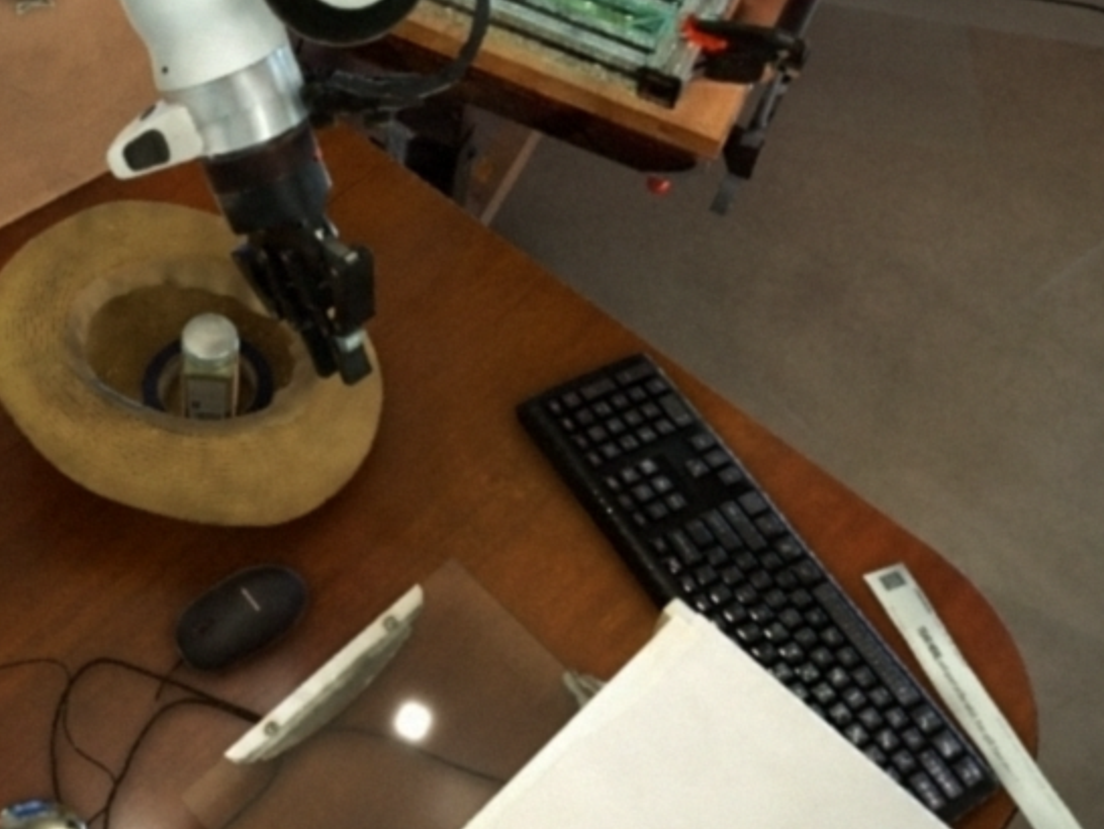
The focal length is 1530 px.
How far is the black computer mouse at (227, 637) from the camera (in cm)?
115.2
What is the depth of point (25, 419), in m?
1.142
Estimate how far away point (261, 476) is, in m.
1.166
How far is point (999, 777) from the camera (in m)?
1.151
